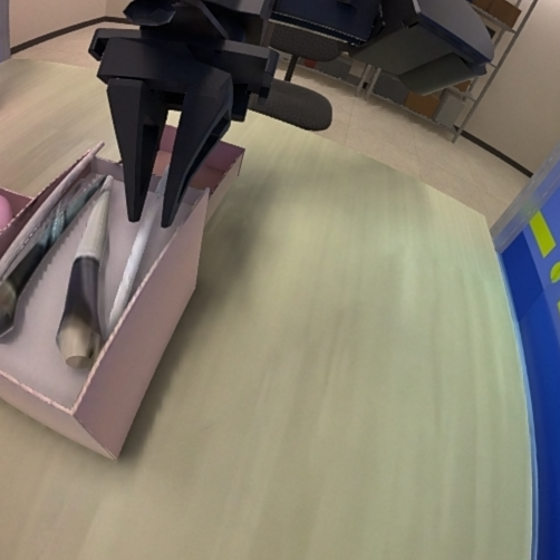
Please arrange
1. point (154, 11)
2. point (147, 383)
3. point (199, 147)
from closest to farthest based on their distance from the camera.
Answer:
1. point (154, 11)
2. point (199, 147)
3. point (147, 383)

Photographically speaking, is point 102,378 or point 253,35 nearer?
point 102,378

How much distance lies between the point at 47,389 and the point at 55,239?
91mm

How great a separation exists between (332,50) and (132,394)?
1628mm

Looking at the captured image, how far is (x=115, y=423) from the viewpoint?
182 mm

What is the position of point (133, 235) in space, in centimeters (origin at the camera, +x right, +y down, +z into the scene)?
(-9.3, -2.8, 20.9)

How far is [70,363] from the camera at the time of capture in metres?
0.141

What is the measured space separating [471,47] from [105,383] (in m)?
0.412

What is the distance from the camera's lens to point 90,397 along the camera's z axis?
135mm

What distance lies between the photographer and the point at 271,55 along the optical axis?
149 millimetres

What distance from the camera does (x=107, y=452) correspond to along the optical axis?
17.8 centimetres

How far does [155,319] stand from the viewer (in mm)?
210

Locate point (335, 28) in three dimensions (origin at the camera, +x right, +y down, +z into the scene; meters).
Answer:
(0.045, -0.216, 0.246)

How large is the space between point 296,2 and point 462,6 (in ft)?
0.674

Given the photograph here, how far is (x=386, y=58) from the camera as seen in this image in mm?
297

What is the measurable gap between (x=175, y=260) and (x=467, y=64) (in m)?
0.356

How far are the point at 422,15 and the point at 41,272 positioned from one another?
13.39 inches

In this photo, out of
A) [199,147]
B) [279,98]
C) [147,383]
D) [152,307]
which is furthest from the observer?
[279,98]

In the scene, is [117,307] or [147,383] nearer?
[117,307]

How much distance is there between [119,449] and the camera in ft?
0.673

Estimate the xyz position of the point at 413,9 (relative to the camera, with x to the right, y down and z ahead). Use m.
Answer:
(0.109, -0.230, 0.221)

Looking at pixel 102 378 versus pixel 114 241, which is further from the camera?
pixel 114 241

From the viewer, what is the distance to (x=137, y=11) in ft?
0.289
